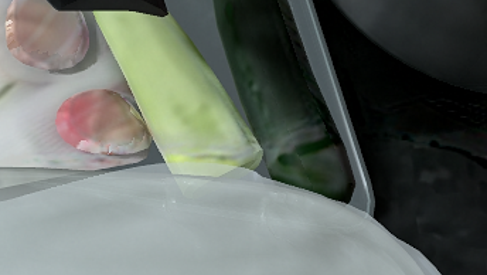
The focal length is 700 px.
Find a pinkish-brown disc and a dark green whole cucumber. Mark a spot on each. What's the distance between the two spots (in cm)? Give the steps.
Pinkish-brown disc: at (53, 31), depth ~ 31.8 cm
Dark green whole cucumber: at (264, 38), depth ~ 29.7 cm
Offset in the image plane ~ 9.3 cm
Depth offset = 31.8 - 29.7 = 2.1 cm
Straight-line distance = sqrt(offset in the image plane**2 + depth offset**2) = sqrt(9.3**2 + 2.1**2) = 9.5 cm
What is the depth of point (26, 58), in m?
0.313
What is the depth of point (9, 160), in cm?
30.0
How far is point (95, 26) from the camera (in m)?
0.331
